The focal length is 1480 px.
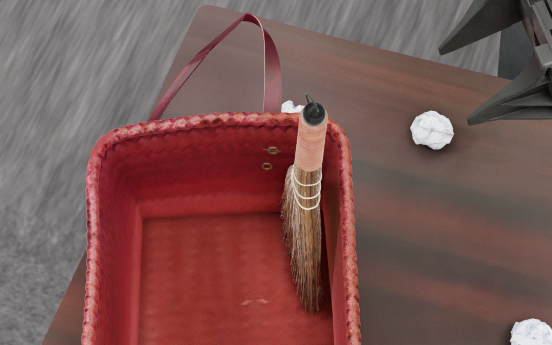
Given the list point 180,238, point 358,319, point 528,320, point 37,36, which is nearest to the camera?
point 358,319

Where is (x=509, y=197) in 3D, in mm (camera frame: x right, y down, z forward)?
(254, 27, 1613)

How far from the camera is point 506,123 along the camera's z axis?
165.7cm

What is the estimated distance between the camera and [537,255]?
5.173ft

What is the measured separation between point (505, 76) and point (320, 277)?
0.458 meters

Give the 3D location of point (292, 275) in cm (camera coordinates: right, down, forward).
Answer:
(1.8, 11.0, 157.6)

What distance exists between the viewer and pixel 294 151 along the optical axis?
1.520m

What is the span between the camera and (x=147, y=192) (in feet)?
5.184

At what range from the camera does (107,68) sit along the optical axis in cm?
260.7

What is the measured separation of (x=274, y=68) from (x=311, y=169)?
0.172m

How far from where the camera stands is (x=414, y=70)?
170.1 centimetres

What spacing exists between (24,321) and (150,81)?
483 mm

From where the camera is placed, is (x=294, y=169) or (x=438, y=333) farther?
(x=438, y=333)

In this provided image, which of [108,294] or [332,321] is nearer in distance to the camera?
[108,294]

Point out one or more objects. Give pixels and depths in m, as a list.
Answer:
- white crumpled paper ball (421, 129): 1.619 m
- broom (297, 212): 1.454 m

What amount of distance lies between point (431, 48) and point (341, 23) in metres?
0.168

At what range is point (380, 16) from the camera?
8.554ft

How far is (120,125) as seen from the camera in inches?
100.34
